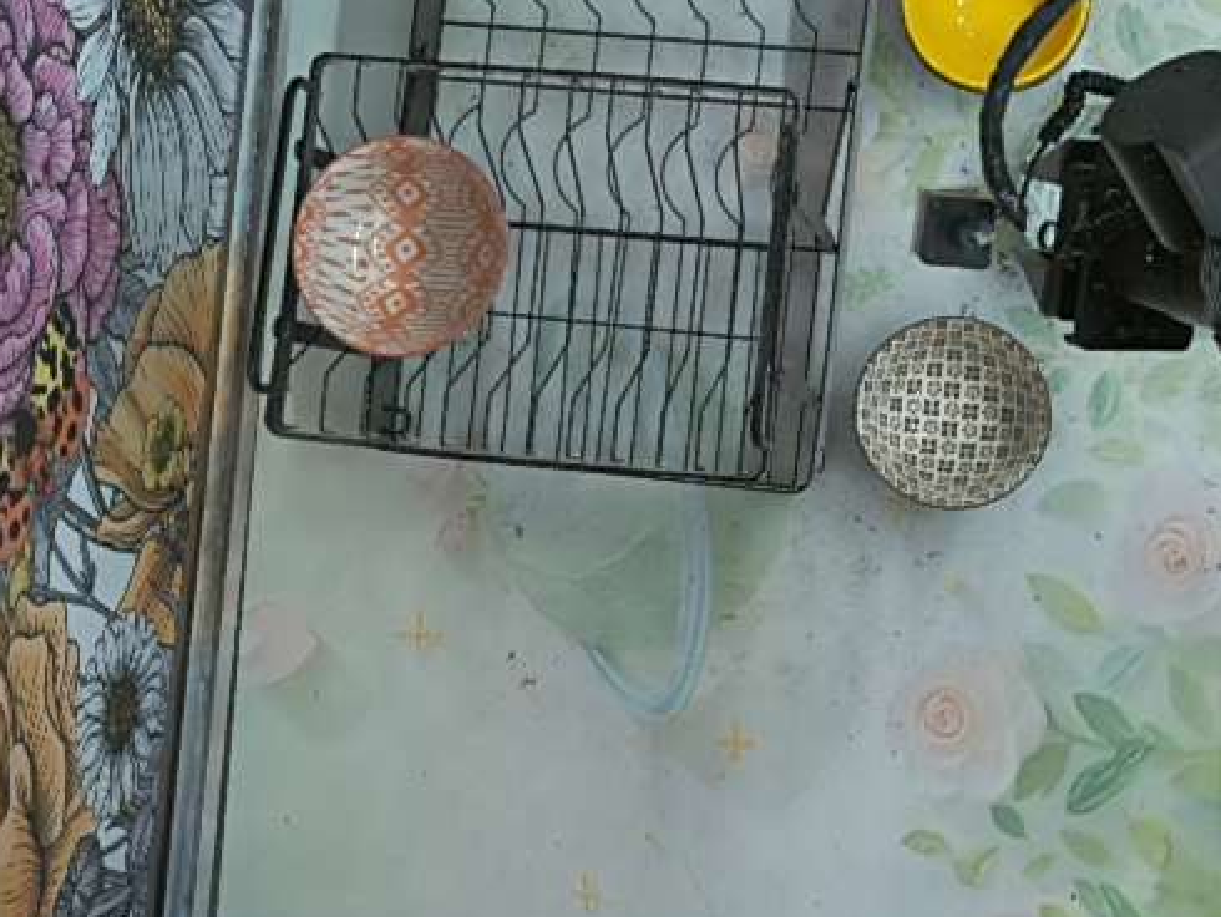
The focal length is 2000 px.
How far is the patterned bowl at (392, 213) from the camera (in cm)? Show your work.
Actual size ≈ 11.6 cm
Edges: (321, 326), (478, 169)
Size in the image = √((478 − 321)² + (326 − 169)²) = 222 px
Depth = focal length × actual size ÷ size in the image = 2000 × 11.6 ÷ 222 = 104.5 cm
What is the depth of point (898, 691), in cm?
125.5
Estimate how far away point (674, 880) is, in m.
1.261
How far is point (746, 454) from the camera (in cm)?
127.3
